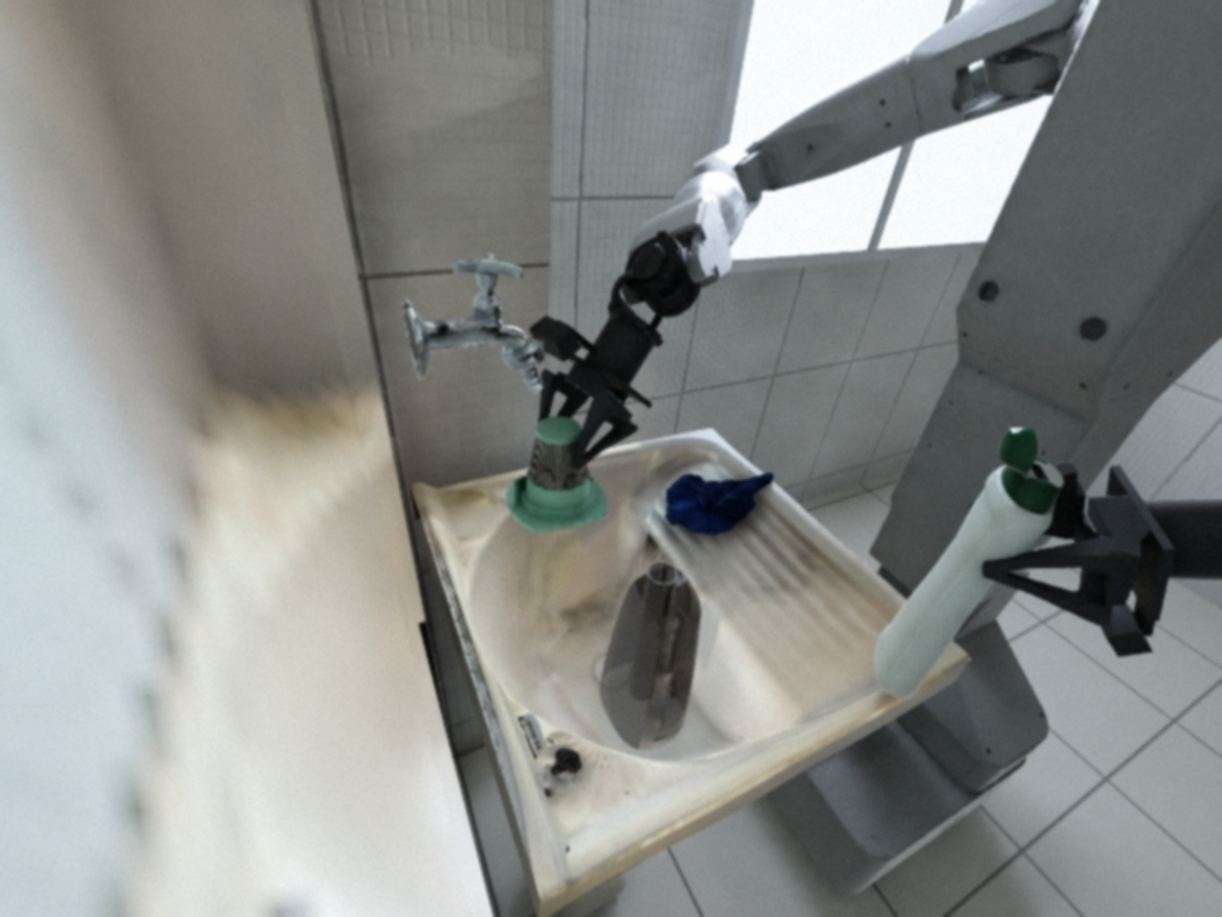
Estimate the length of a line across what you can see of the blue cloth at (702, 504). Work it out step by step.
Real span ~ 13.3 cm
Opposite edges: (668, 505), (755, 503)
Span in pixels = sqrt((755 - 668)**2 + (505 - 503)**2) = 87 px
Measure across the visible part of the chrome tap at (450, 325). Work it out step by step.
Real span ~ 9.0 cm
Opposite edges: (404, 321), (526, 334)
Span in pixels = sqrt((526 - 404)**2 + (334 - 321)**2) = 123 px
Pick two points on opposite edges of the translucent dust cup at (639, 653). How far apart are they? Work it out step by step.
Real span ~ 11.1 cm
Opposite edges: (608, 647), (695, 664)
Span in pixels = sqrt((695 - 608)**2 + (664 - 647)**2) = 89 px
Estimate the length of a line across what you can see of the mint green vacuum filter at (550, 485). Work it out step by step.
Real span ~ 9.9 cm
Opposite edges: (534, 441), (566, 528)
Span in pixels = sqrt((566 - 534)**2 + (528 - 441)**2) = 93 px
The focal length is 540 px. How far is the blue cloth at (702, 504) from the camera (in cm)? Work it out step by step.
Distance = focal length * real span / span in pixels = 540 * 13.3 / 87 = 82.6 cm
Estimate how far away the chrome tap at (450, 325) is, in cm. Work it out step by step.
Distance = focal length * real span / span in pixels = 540 * 9.0 / 123 = 39.5 cm
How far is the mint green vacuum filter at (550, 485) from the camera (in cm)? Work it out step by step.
Distance = focal length * real span / span in pixels = 540 * 9.9 / 93 = 57.5 cm
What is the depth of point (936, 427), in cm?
82.5
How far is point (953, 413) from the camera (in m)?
0.796
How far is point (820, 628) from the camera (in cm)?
68.1
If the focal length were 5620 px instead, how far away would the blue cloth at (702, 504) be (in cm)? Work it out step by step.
Distance = focal length * real span / span in pixels = 5620 * 13.3 / 87 = 859.1 cm
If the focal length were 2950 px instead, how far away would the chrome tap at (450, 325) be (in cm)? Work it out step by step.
Distance = focal length * real span / span in pixels = 2950 * 9.0 / 123 = 215.9 cm
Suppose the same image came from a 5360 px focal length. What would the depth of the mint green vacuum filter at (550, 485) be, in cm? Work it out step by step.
Distance = focal length * real span / span in pixels = 5360 * 9.9 / 93 = 570.6 cm
